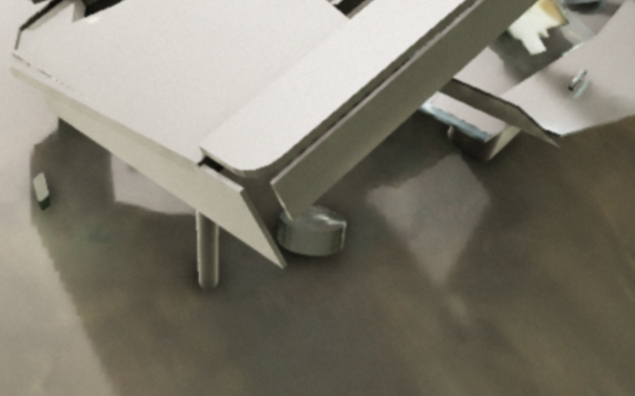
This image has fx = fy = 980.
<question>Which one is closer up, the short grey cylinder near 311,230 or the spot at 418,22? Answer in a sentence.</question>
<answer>In this photo, of the short grey cylinder near 311,230 and the spot at 418,22, the one closer to the camera is the spot at 418,22.</answer>
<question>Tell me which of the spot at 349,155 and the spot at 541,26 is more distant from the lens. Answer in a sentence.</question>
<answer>Of the spot at 349,155 and the spot at 541,26, the one farther from the camera is the spot at 541,26.</answer>
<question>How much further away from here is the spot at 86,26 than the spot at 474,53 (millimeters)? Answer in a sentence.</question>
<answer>How much farther the spot at 86,26 is than the spot at 474,53 from the camera: 107mm.</answer>
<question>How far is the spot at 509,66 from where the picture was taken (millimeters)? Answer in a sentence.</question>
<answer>The image puts the spot at 509,66 at a depth of 506mm.</answer>
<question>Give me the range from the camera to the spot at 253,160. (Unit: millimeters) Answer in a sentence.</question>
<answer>The camera sees the spot at 253,160 at a depth of 350mm.</answer>
